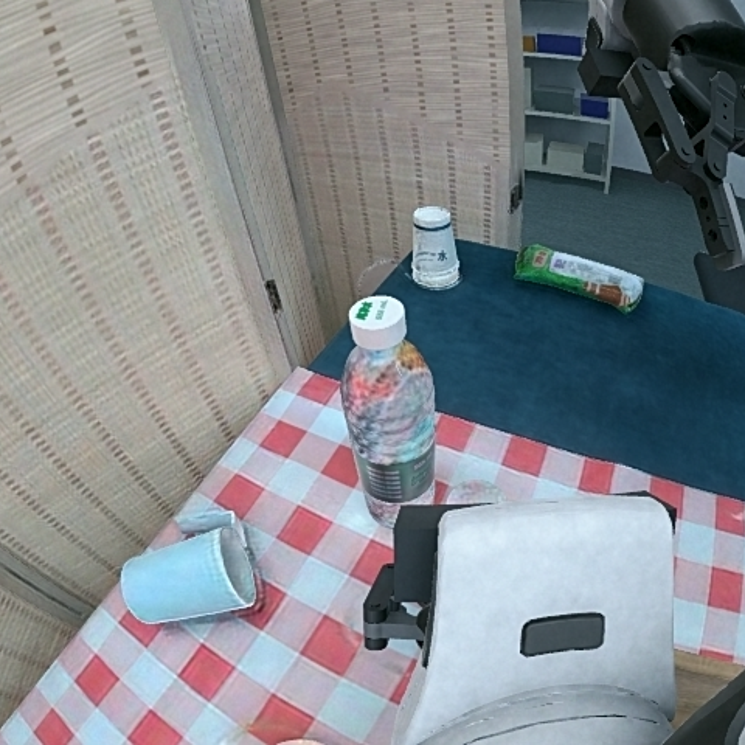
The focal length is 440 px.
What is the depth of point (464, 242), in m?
0.737
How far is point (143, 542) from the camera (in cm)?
58.2
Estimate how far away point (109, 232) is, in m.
0.366
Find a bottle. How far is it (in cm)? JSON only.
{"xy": [391, 395], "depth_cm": 26.2}
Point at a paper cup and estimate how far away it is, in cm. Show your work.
Location: (433, 219)
Edge pixels: (412, 241), (454, 241)
Span in pixels = 454 - 412 = 42 px
Real span ≈ 6.2 cm
Depth = focal length × real span / span in pixels = 440 × 6.2 / 42 = 65.0 cm
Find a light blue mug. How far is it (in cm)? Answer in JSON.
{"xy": [205, 564], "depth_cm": 30.8}
